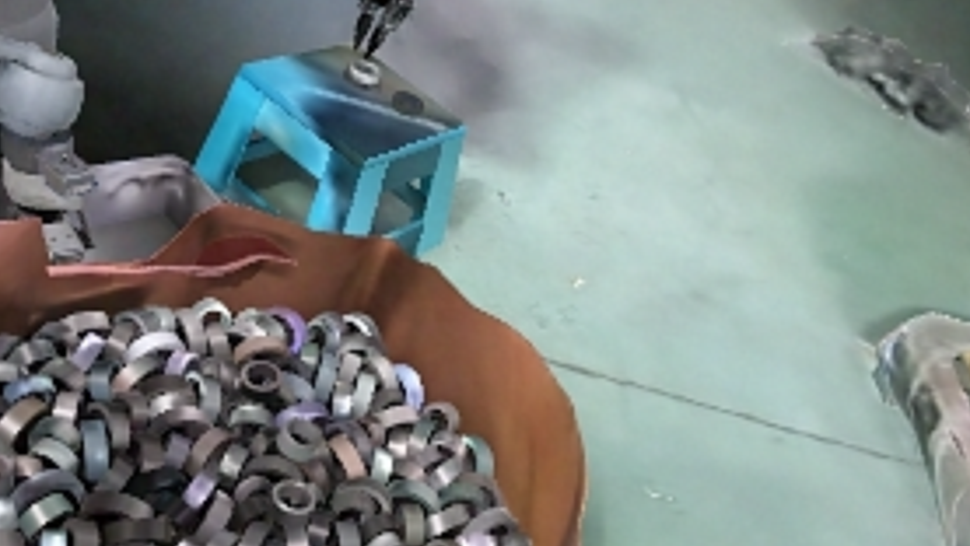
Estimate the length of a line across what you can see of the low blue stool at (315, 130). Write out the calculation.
Real span ~ 39.6 cm
Opposite edges: (224, 100), (454, 177)
Span in the image = sqrt((454 - 224)**2 + (177 - 100)**2) = 243 px
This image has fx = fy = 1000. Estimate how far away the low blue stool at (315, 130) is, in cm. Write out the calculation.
Distance from the camera = focal length * real span / span in the image = 1000 * 39.6 / 243 = 163.0 cm
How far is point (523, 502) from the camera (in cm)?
90.5
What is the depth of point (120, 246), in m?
1.52
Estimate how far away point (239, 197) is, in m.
1.64
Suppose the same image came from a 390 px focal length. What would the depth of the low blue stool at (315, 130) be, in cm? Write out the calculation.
Distance from the camera = focal length * real span / span in the image = 390 * 39.6 / 243 = 63.6 cm
